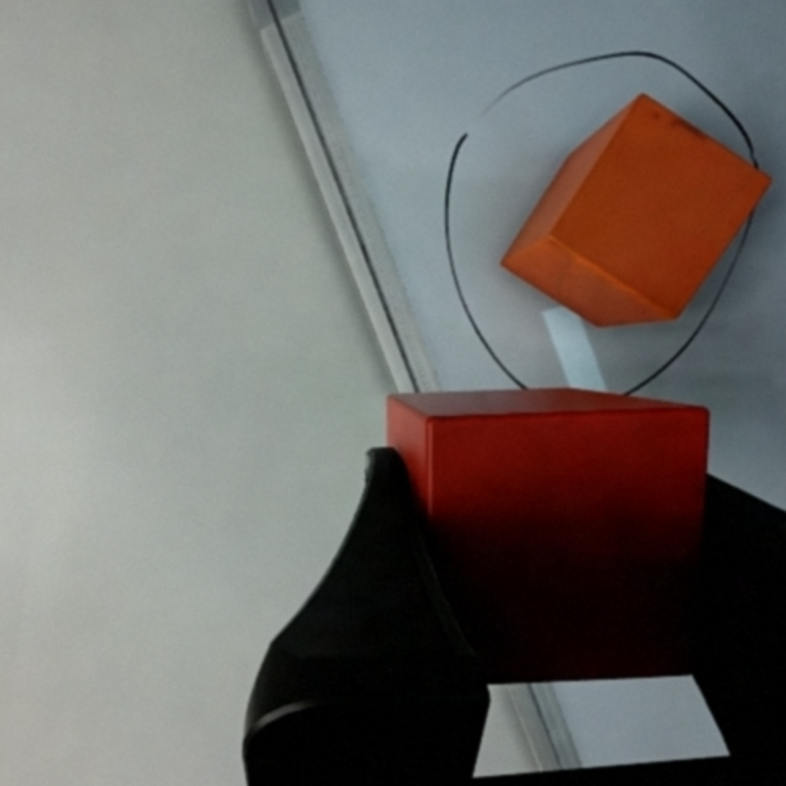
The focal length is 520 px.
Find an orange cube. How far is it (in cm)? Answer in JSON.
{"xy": [672, 225], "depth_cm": 16.1}
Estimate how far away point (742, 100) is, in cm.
20.3
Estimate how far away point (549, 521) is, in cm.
9.1
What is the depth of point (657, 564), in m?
0.092
